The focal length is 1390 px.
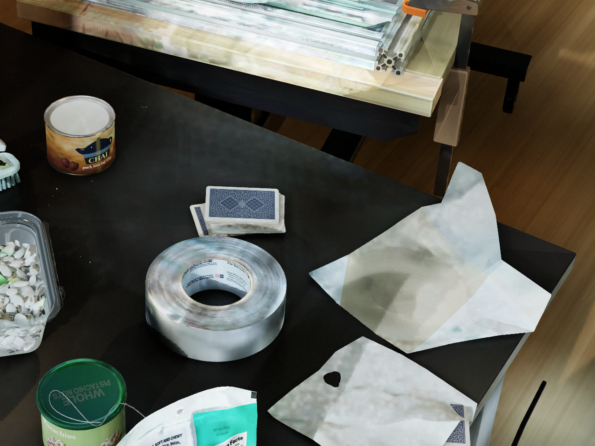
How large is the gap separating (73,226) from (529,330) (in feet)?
1.79

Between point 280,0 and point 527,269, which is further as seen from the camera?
point 280,0

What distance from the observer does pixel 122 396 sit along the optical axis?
1362 mm

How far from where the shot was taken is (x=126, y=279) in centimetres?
158.5

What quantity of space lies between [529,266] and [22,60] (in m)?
0.75

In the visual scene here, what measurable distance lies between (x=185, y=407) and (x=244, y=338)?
306 mm

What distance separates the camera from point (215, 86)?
1929 millimetres

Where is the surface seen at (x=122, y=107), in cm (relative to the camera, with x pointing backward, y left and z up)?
(-183.8, 23.1, 15.3)

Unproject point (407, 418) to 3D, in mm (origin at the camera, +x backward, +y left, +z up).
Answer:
(-1427, -113, -201)

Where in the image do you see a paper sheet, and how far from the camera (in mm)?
(440, 253), 1652 mm

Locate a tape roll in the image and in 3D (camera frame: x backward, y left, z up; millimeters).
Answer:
[167, 277], at (-1524, 142, -60)

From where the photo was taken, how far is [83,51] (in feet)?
6.46

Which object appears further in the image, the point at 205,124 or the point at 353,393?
the point at 205,124

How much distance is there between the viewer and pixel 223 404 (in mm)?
1200

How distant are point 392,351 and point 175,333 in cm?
23.8

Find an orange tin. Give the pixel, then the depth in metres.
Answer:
(84, 151), 1.698 metres

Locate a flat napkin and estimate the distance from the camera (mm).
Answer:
(393,416), 1437 mm

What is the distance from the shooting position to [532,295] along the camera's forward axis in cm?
157.7

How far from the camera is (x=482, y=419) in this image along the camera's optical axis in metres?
1.75

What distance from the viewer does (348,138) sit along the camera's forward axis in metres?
2.85
